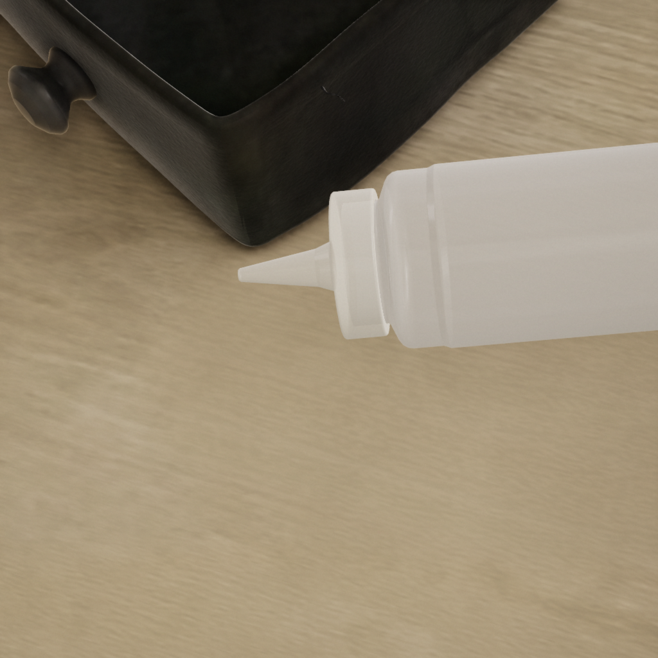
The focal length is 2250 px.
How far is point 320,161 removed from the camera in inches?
24.87

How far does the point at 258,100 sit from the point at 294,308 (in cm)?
7.4

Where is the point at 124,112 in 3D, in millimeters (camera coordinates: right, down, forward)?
(-58, -61, 634)

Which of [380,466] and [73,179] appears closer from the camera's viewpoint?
[380,466]

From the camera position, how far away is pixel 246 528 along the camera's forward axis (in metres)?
0.618

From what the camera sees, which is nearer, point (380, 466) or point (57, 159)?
point (380, 466)

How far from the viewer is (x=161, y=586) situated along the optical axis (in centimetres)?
61.5

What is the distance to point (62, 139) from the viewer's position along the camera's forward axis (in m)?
0.676

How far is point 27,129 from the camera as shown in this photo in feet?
2.227

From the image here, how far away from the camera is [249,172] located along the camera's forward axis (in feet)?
2.012

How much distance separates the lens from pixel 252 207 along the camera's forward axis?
63.0 cm

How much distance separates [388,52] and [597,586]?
0.156 metres

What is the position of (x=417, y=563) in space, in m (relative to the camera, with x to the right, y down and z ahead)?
(0.024, 0.063, 0.608)

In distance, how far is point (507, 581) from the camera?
0.603 m

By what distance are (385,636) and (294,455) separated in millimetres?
58

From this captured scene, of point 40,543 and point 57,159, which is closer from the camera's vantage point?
point 40,543

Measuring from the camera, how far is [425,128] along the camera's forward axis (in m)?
0.661

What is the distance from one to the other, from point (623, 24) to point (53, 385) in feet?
0.651

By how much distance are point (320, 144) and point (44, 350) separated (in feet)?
0.331

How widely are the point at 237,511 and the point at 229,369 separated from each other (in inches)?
1.69

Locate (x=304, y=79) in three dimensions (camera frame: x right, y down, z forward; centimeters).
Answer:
(-0.6, -6.6, 59.5)
